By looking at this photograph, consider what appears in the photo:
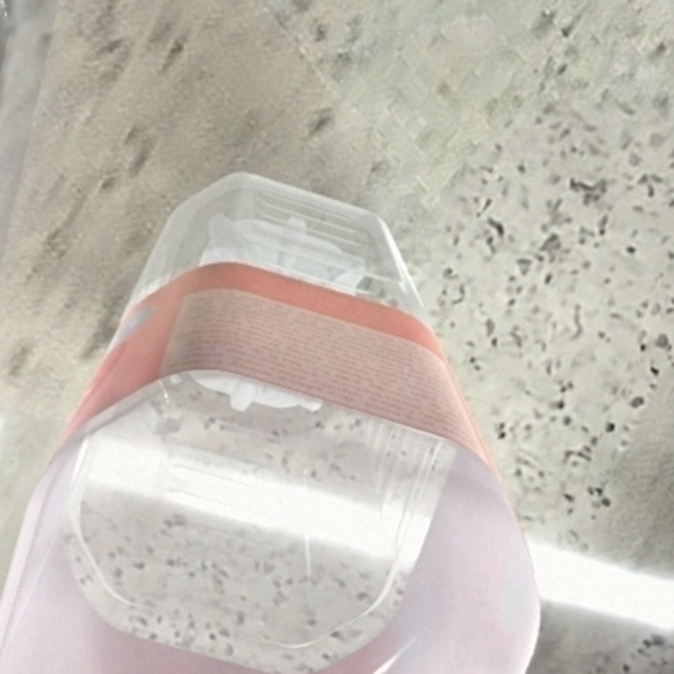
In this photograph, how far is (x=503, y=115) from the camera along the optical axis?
1.359 feet

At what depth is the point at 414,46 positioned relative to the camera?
408 mm

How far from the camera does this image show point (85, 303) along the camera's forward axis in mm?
424

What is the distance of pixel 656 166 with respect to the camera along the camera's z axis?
1.379 ft

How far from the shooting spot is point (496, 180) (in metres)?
0.419

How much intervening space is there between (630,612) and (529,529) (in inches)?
1.91

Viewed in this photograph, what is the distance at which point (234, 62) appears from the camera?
1.335ft

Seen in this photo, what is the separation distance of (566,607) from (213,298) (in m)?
0.262

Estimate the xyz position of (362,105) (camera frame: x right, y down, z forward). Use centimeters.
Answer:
(0.8, -7.2, 41.2)

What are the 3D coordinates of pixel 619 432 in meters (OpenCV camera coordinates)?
(0.094, 0.032, 0.443)

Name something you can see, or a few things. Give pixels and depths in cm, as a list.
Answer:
- large clear bottle [283,375]: 19.9 cm

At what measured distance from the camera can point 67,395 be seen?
43.2 cm

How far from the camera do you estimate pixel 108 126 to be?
1.346 ft
